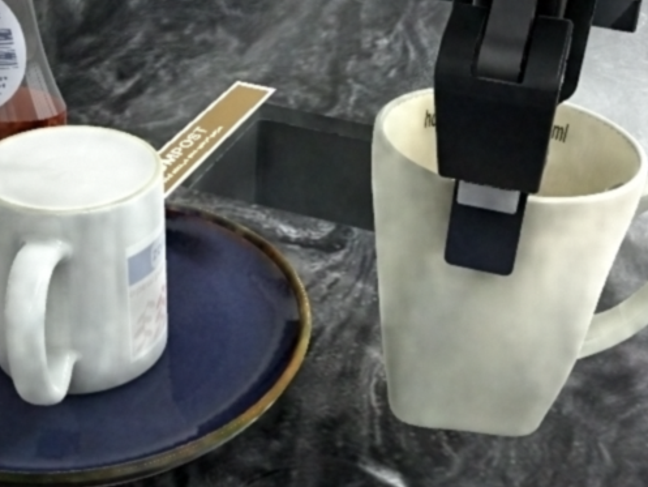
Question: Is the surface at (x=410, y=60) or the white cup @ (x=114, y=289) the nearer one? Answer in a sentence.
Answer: The closer one is the white cup @ (x=114, y=289).

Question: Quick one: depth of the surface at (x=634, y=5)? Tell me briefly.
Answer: 106.3 cm or so.

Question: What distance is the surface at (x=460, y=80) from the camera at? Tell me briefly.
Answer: Approximately 21.1 cm.

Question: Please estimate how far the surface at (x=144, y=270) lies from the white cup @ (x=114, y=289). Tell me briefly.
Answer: 1.6 cm

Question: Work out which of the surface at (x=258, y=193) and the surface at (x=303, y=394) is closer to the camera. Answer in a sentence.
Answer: The surface at (x=303, y=394) is closer.

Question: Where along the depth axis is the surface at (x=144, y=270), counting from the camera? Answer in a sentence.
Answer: Its depth is about 42.5 cm.

